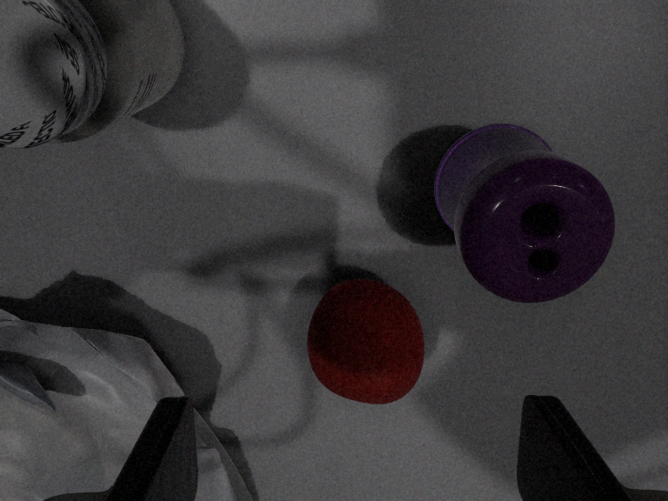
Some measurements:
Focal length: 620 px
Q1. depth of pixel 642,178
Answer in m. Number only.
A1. 0.234

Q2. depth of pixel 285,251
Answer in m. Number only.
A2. 0.247

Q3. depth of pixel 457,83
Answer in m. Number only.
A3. 0.222

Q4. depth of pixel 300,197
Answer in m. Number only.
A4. 0.239

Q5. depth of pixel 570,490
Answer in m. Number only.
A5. 0.101

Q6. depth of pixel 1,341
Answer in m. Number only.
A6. 0.208

